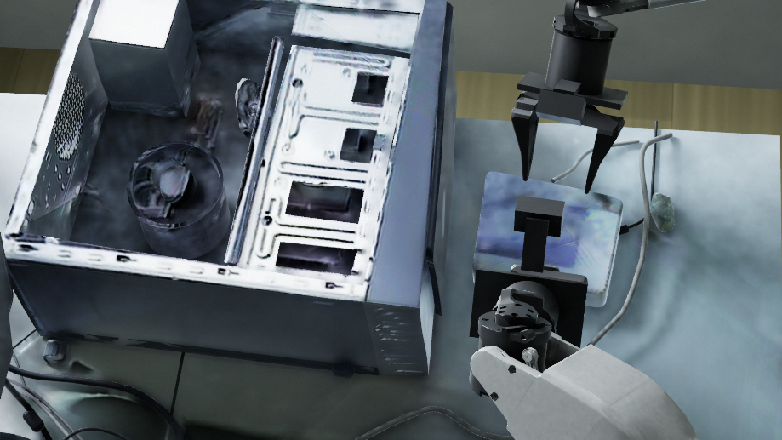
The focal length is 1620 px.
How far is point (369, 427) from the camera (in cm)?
158.2
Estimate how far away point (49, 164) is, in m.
1.611
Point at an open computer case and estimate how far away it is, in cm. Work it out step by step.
Position in the image: (161, 218)
Endpoints: (30, 147), (452, 192)
Apparent size = sqrt((452 - 30)**2 + (192 - 147)**2) = 424 px
Physical size ~ 41.3 cm
Distance = focal length * physical size / apparent size = 1620 * 41.3 / 424 = 157.8 cm
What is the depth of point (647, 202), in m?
1.655
